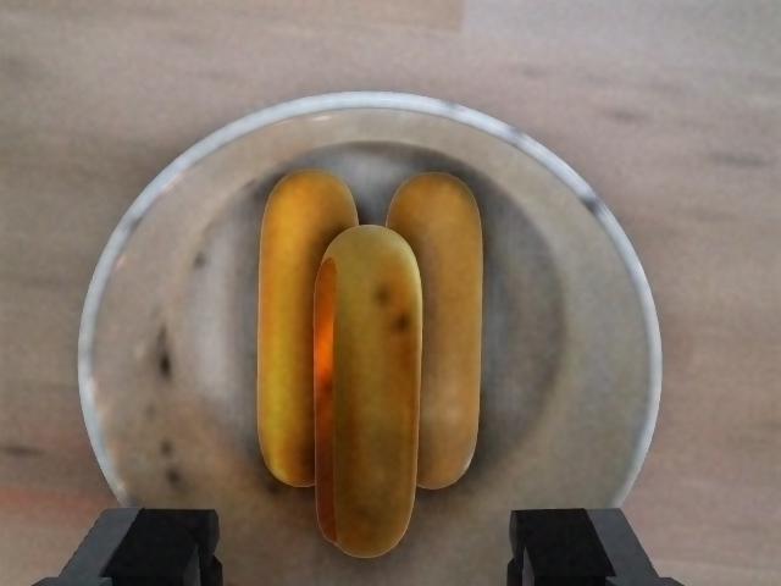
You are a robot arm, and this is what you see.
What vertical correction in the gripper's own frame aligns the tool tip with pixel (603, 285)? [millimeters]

You'd move 24 millimeters up.

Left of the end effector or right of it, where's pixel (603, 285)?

Going by the photo, right.

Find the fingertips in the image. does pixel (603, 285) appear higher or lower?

Pixel (603, 285) is higher in the image.

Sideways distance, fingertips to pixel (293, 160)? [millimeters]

For pixel (293, 160): 18 millimeters to the left.

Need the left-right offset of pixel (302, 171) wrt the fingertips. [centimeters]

I'd say 1.5 centimeters to the left.

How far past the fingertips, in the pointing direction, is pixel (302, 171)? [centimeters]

6.9 centimeters ahead.

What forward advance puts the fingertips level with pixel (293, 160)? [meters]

That'd be 0.074 meters.

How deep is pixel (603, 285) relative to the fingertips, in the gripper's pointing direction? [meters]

0.053 meters.

